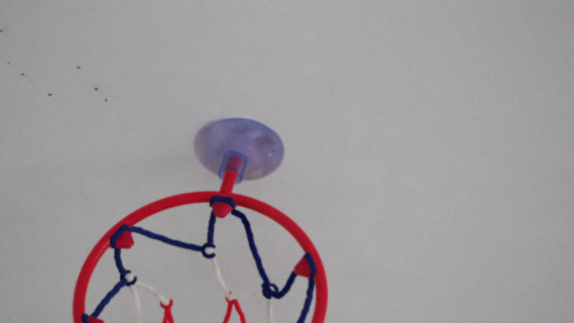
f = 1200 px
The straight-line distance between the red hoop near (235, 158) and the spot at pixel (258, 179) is twenty-six millimetres.
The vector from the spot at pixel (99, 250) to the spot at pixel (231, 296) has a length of seventy-seven millimetres.
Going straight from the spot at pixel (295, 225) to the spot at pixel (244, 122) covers fifty millimetres.
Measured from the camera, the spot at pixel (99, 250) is five hundred one millimetres away.
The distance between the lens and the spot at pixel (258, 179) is five hundred forty-seven millimetres.
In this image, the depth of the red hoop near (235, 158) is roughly five hundred twenty-four millimetres.
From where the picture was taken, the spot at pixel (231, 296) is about five hundred fifty-one millimetres away.
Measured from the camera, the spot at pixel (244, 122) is five hundred twenty millimetres away.
